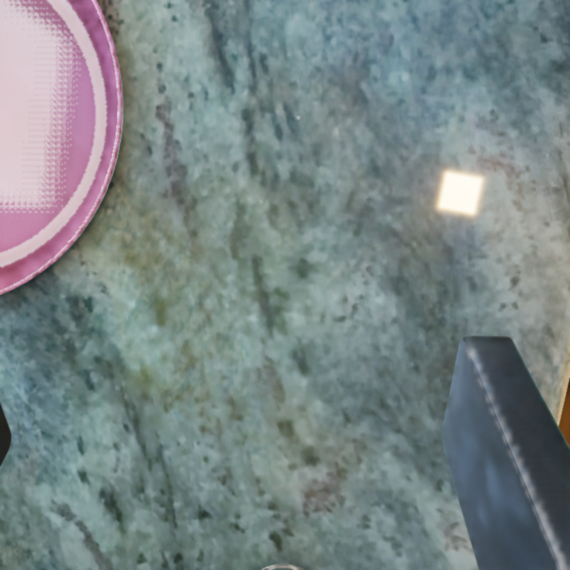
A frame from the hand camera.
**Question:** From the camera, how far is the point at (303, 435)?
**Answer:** 30.2 centimetres

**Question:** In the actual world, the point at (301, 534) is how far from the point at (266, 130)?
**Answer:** 20.3 centimetres

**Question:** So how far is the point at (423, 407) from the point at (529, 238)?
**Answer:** 9.6 centimetres

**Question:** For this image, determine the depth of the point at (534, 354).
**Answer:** 29.1 centimetres

